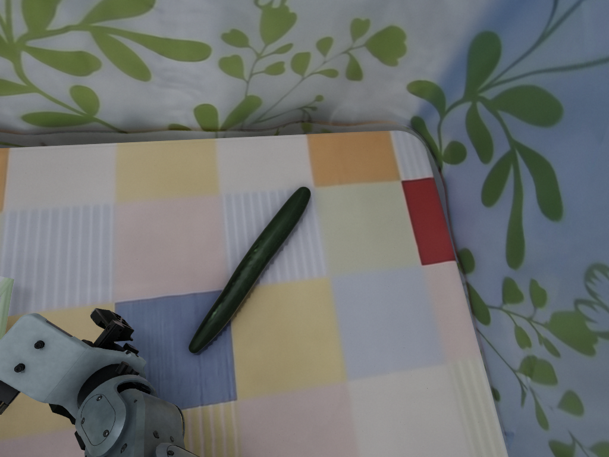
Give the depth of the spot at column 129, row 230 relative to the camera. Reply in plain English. Approximately 540 mm.
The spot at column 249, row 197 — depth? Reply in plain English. It's roughly 581 mm from the lens.
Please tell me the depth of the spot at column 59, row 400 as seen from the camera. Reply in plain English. The camera is 306 mm from the spot at column 59, row 400.
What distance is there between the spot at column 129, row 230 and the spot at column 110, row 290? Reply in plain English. I'd say 85 mm.
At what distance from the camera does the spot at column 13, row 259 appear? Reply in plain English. Depth: 508 mm.
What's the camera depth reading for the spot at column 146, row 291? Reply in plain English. Depth: 516 mm.
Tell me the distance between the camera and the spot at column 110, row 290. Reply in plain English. It's 510 mm away.
